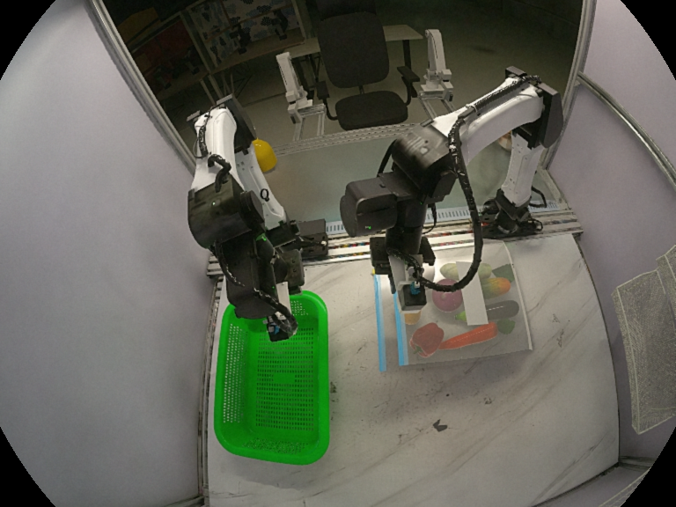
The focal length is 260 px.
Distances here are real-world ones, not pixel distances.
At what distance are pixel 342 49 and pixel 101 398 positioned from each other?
6.801ft

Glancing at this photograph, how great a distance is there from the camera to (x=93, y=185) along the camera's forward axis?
14.55 inches

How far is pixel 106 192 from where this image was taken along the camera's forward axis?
0.405 meters

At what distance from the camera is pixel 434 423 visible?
450 mm

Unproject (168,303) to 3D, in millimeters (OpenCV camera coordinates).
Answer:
(-439, 129, 572)

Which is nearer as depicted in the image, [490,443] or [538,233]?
[490,443]

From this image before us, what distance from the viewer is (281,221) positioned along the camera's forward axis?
576mm

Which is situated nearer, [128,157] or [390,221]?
[390,221]

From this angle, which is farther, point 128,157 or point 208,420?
point 208,420

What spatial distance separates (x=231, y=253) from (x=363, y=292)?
1.314 ft

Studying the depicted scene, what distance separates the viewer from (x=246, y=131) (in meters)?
0.427

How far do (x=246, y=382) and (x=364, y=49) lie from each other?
197.2cm

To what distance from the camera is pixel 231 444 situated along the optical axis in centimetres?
41.8

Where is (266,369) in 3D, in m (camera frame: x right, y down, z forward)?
(-0.176, 0.284, 0.583)

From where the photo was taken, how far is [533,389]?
1.387 ft

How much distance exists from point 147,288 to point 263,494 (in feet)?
1.874

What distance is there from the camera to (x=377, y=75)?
5.167ft
